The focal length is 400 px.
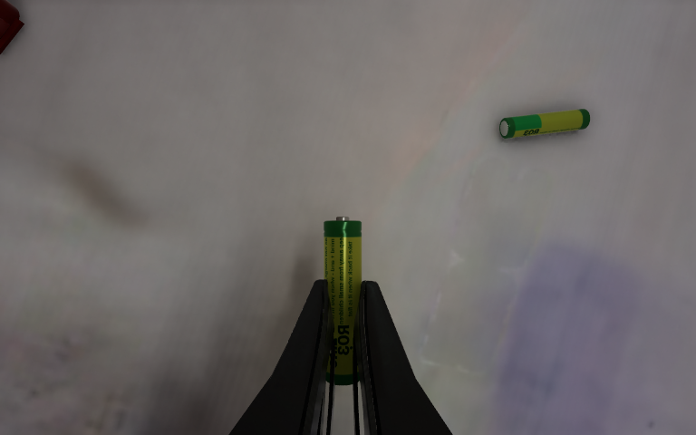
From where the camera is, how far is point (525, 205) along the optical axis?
201 mm

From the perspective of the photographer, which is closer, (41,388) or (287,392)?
(287,392)

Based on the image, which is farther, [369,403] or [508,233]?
[508,233]

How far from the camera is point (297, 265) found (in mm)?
188

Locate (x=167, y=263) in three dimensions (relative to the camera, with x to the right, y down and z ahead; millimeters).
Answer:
(-82, 21, 182)

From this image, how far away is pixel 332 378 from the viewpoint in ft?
0.33

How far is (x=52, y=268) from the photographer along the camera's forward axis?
177 mm

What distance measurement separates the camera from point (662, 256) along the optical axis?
0.21 meters

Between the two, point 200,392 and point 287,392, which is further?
point 200,392

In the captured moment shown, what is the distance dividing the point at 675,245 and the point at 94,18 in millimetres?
307

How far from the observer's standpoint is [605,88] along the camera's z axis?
8.24 inches

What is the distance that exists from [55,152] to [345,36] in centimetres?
14.4

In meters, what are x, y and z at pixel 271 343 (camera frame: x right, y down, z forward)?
(-0.035, 0.058, 0.185)

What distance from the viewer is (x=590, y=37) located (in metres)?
0.21

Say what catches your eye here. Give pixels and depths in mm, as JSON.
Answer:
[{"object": "yellow-green battery", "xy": [575, 120], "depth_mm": 196}]

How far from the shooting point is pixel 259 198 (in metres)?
0.19

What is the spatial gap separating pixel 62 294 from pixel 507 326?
0.21 m

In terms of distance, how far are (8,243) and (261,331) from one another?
116mm
